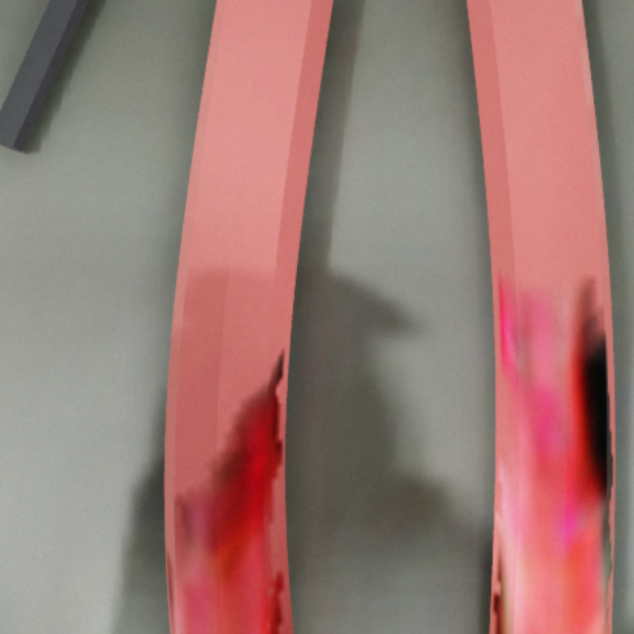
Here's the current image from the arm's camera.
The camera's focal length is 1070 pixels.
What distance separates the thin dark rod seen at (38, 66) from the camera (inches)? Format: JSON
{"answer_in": 5.3}
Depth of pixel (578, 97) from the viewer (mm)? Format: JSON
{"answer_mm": 121}
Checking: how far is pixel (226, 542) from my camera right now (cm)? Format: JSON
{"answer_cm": 11.8}
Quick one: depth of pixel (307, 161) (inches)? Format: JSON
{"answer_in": 5.0}
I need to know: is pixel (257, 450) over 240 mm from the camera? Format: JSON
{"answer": false}
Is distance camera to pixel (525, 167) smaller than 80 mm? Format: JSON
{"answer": false}
